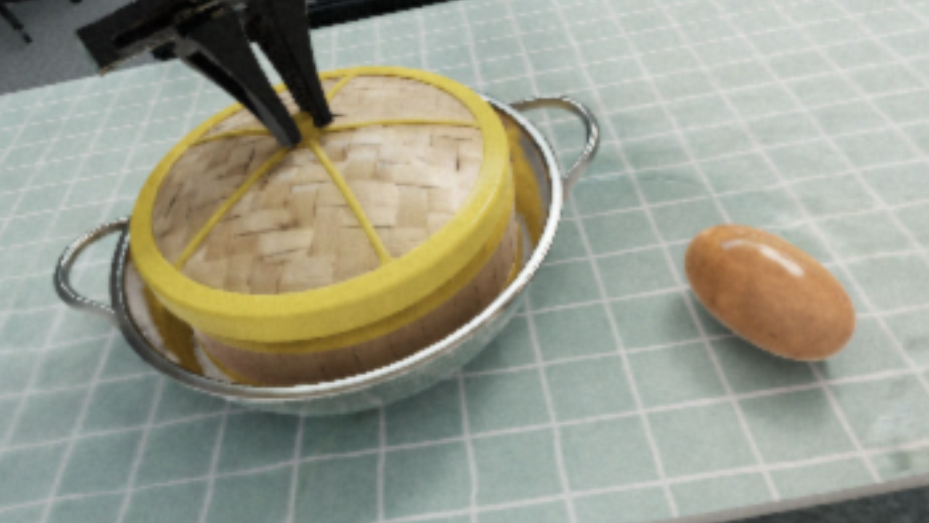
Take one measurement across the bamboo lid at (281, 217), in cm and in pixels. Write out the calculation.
Real size ~ 20.8 cm
Edge pixels: (135, 266), (506, 142)
Size in pixels = sqrt((506 - 135)**2 + (266 - 142)**2) = 391 px
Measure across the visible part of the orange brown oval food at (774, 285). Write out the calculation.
Real size ~ 5.4 cm
Edge pixels: (740, 336), (798, 250)
Size in pixels = sqrt((798 - 740)**2 + (336 - 250)**2) = 104 px
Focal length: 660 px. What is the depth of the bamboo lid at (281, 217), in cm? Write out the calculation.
Distance = focal length * real size / size in pixels = 660 * 20.8 / 391 = 35.1 cm
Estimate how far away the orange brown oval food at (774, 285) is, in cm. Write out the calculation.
Distance = focal length * real size / size in pixels = 660 * 5.4 / 104 = 34.3 cm
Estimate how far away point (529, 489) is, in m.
0.333
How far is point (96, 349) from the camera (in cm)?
45.2
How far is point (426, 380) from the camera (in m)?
0.338
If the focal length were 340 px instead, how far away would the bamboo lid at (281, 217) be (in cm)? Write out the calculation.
Distance = focal length * real size / size in pixels = 340 * 20.8 / 391 = 18.1 cm
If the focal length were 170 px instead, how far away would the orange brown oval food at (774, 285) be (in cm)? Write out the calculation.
Distance = focal length * real size / size in pixels = 170 * 5.4 / 104 = 8.8 cm
